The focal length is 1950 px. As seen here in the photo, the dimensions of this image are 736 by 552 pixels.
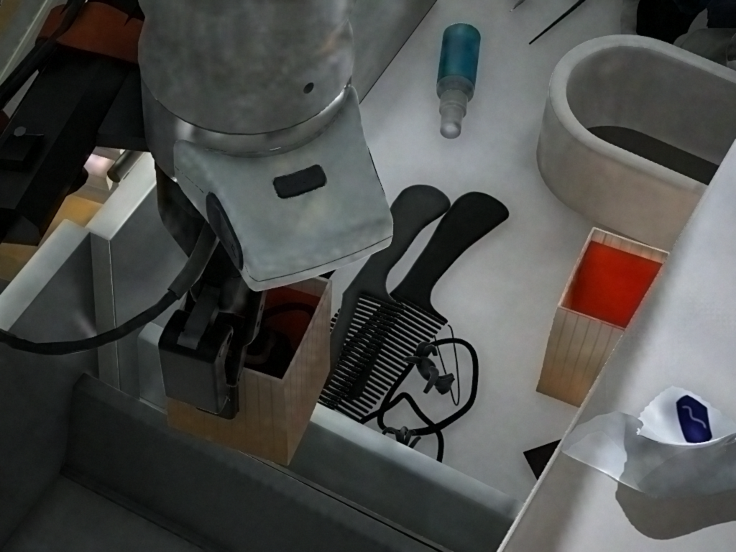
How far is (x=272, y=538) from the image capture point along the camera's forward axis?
1.178 m

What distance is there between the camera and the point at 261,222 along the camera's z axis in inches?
30.31

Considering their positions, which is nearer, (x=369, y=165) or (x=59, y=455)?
(x=369, y=165)

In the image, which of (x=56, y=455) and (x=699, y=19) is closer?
(x=56, y=455)

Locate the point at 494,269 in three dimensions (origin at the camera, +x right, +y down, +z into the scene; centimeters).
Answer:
(8.7, -0.4, 134.2)

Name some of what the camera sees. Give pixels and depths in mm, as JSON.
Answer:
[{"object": "dark grey comb", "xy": [435, 202], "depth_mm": 1364}, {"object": "wide black comb", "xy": [476, 212], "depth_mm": 1361}]

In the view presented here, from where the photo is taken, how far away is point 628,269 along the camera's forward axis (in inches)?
49.91

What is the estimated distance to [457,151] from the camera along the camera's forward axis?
1.406 metres

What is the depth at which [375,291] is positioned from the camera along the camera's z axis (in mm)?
1307

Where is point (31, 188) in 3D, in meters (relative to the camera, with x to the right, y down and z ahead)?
(-0.138, -0.036, 0.802)

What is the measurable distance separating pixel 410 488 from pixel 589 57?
37.3 cm

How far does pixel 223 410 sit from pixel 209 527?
0.887ft

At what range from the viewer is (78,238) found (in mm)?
1100

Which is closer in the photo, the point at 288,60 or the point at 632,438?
the point at 288,60

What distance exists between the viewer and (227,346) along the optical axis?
34.18 inches

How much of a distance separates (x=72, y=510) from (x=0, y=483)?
0.081 m

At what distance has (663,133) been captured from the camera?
1439 millimetres

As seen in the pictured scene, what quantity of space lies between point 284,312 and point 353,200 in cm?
21.5
